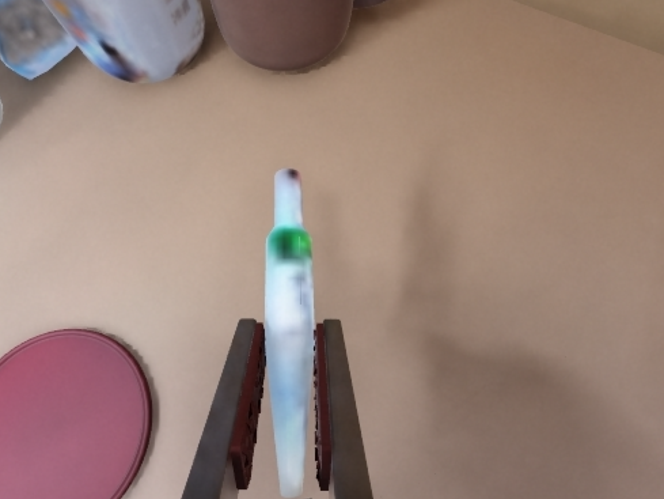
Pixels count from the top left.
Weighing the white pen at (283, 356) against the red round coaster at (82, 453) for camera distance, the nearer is the white pen.
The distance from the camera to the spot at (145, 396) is 14.3 centimeters.
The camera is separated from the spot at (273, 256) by 10.2 centimeters.
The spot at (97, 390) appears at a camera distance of 14.4 centimeters.
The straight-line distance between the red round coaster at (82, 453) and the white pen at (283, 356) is 12.8 centimeters.
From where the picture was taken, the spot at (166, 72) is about 20.4 centimeters away.
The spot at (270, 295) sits 9.9 centimeters from the camera.
